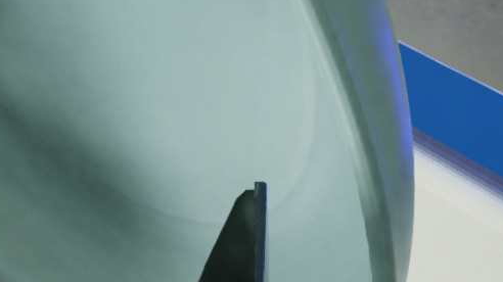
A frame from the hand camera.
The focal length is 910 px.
1. What is the fingertip distance to the point at <422, 157>, in centimeters?
25.4 cm
